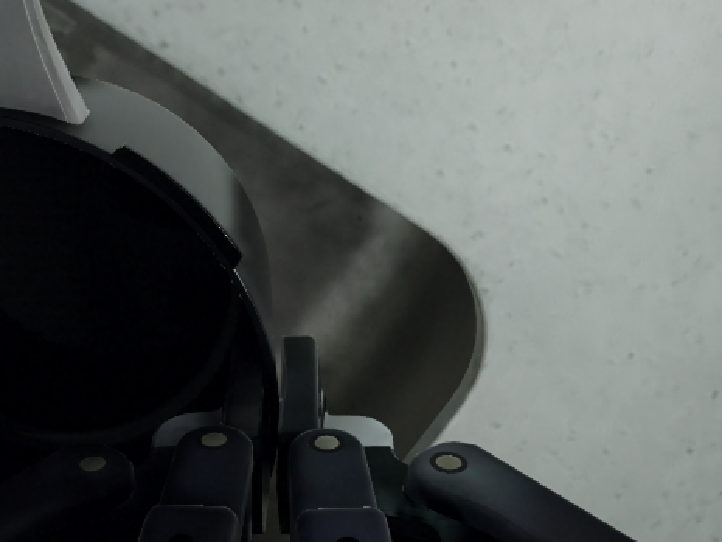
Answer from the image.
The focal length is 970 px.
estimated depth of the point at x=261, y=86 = 28.1 cm.
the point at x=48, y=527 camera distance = 13.6 cm.
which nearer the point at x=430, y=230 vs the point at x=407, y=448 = The point at x=430, y=230.
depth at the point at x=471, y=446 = 15.3 cm.
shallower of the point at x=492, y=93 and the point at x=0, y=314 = The point at x=0, y=314.
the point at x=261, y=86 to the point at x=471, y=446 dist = 15.8 cm.
